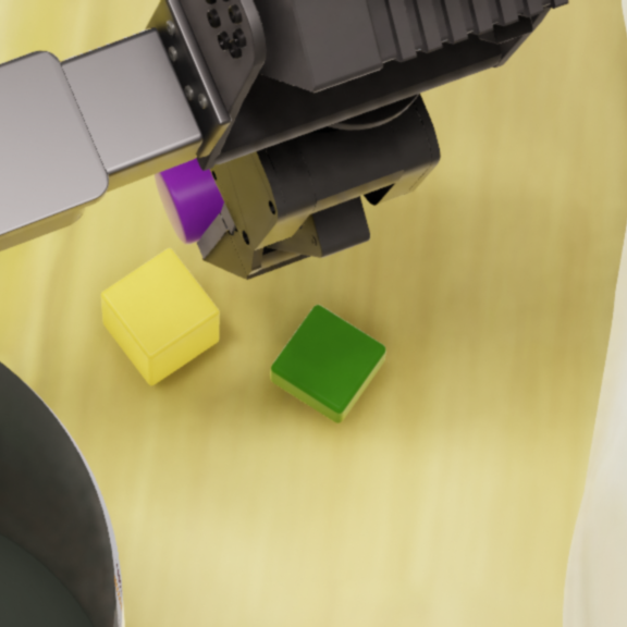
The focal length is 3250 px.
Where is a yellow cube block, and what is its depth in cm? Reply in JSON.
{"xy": [148, 333], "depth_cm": 114.7}
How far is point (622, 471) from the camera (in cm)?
99.1
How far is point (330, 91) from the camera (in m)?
0.92
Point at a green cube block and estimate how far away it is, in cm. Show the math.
Position in the image: (340, 355)
Edges: (302, 401), (353, 325)
Span in pixels = √((353 - 302)² + (401 - 325)²) = 92 px
Physical span ≈ 3.3 cm
Distance = focal length × physical span / span in pixels = 3250 × 3.3 / 92 = 116.6 cm
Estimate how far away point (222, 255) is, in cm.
104.8
